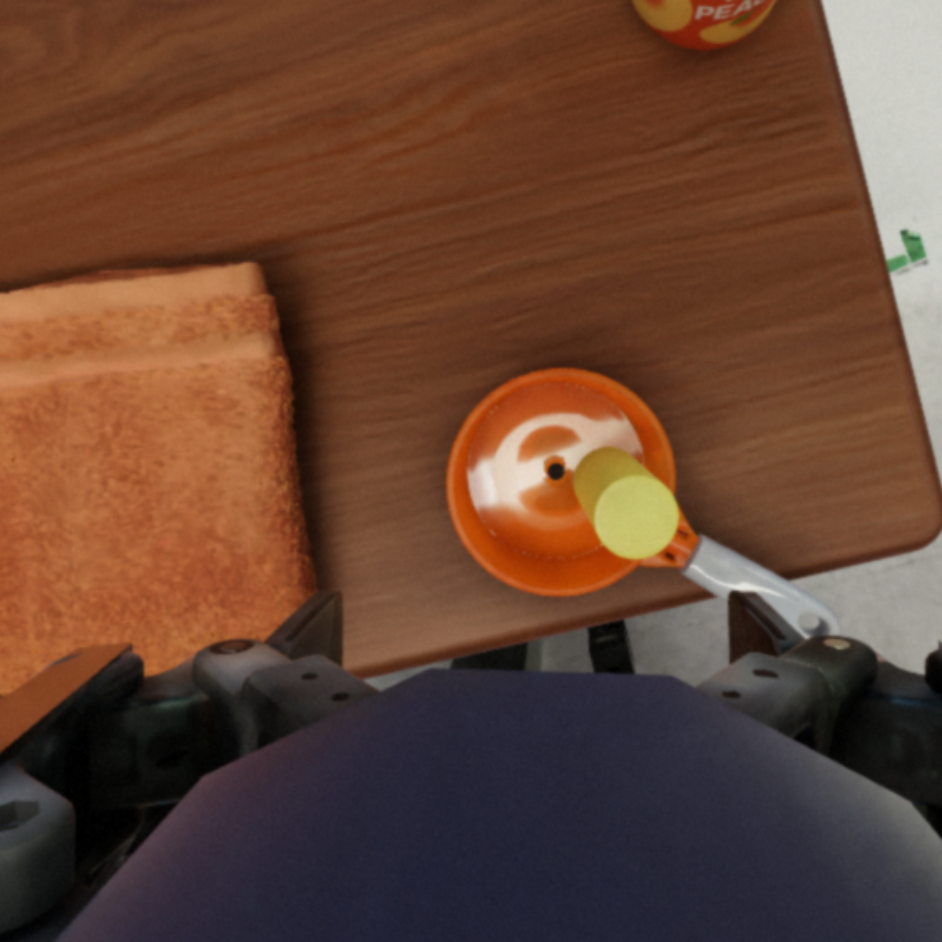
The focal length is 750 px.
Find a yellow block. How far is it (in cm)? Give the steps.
Position in the image: (639, 522)
Edges: (589, 521), (660, 481)
Size in the image = √((660 − 589)² + (521 − 481)²) = 81 px
True size ≈ 2.9 cm
Depth = focal length × true size ÷ size in the image = 750 × 2.9 ÷ 81 = 26.9 cm
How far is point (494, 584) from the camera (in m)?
0.33
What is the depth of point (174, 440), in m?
0.31
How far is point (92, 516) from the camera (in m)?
0.30
